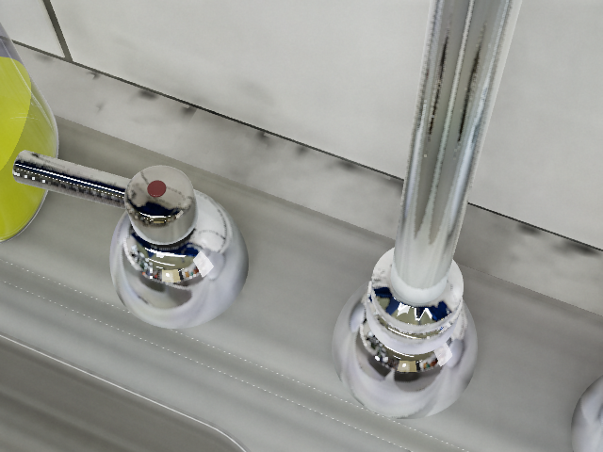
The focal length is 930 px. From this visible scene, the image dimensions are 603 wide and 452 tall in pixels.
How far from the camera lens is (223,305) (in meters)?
0.387

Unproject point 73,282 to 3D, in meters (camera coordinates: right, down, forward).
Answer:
(-0.098, 0.024, 0.400)

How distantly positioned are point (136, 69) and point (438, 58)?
0.845 ft

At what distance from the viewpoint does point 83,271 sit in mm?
402

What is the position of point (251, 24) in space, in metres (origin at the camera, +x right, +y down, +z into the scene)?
(-0.020, -0.081, 0.372)

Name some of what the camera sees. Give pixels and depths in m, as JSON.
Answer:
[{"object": "faucet handle", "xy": [154, 203], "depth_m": 0.343}, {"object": "faucet spout", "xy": [473, 77], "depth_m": 0.209}]

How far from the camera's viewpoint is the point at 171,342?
1.282ft

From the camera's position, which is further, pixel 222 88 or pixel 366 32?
pixel 222 88

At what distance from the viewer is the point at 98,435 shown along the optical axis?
461mm

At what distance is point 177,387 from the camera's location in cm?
38.5

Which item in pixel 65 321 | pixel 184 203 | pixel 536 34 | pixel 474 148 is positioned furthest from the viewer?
pixel 65 321

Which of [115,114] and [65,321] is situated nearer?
[65,321]

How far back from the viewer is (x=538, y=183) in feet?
1.252

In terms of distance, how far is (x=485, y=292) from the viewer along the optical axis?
0.393m

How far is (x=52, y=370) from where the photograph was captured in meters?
0.407

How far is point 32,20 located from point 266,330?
0.189 m

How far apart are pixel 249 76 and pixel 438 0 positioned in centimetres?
21.6

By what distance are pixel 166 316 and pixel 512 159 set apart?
0.154 meters
